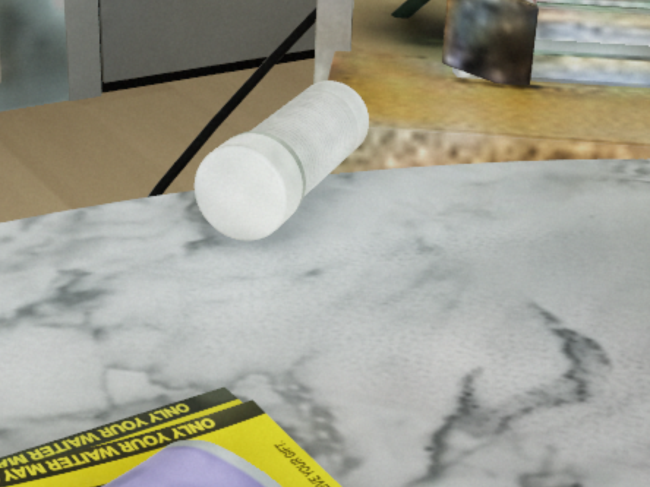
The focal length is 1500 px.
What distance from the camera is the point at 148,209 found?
511 millimetres

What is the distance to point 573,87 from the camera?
2.325 ft

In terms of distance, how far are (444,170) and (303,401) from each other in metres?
0.169

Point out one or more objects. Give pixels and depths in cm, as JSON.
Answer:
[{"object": "white tube", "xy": [330, 104], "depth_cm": 52.9}]

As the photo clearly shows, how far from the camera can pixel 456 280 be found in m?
0.468

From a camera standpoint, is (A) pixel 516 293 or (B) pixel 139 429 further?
(A) pixel 516 293

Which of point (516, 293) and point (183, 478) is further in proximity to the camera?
point (516, 293)

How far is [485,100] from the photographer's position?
2.255ft

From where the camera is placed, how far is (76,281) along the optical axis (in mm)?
462

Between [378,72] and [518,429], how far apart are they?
13.81 inches

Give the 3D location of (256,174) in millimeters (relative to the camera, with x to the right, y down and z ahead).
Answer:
(-22, -22, 477)

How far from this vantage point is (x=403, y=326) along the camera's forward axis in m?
0.440

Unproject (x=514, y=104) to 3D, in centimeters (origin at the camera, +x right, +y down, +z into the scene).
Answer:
(8.7, -6.4, 68.4)

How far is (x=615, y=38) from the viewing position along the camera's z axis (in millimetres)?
696

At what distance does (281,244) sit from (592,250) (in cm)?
10.2

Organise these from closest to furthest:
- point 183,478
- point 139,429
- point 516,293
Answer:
1. point 183,478
2. point 139,429
3. point 516,293

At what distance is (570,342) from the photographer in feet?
1.421

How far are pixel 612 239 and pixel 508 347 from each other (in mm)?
86
